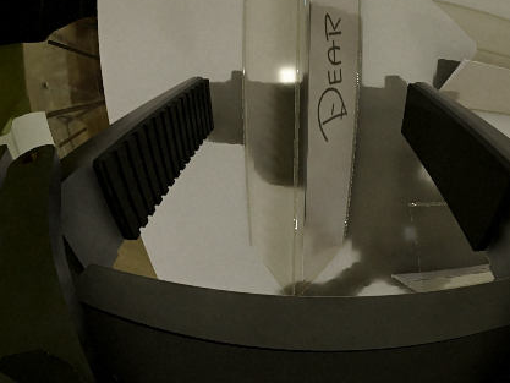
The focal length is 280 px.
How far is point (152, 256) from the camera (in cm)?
18.8
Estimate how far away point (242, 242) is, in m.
0.177
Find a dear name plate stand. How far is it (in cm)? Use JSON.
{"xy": [314, 154], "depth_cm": 11.5}
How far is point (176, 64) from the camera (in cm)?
14.1
